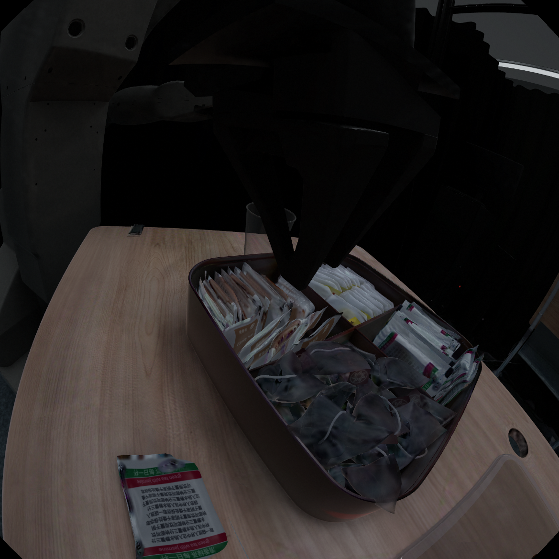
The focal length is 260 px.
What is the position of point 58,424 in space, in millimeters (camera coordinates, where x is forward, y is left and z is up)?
(118, 163, -106)

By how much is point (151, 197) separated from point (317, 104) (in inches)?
58.96

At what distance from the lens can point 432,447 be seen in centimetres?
14.1

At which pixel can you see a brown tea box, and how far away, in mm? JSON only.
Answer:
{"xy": [275, 433], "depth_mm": 131}

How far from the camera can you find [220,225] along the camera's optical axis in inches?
61.59

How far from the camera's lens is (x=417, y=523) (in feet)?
0.381

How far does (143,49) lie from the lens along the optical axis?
0.789m

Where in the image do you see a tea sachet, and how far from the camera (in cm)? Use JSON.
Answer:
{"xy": [182, 510], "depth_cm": 10.4}

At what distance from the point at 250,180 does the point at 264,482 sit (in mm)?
184

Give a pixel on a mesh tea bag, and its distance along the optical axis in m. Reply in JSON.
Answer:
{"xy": [345, 442], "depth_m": 0.117}

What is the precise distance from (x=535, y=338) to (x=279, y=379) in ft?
5.987

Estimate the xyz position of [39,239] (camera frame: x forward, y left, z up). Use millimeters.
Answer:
(314, 426, 73)

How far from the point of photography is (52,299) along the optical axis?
8.40 inches

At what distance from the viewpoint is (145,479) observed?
0.113 metres

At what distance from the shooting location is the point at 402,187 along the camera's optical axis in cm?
9.4

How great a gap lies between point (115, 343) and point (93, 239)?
9.34 inches

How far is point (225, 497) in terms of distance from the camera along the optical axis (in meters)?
0.124

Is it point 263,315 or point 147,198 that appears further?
point 147,198

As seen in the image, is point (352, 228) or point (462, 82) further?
point (462, 82)
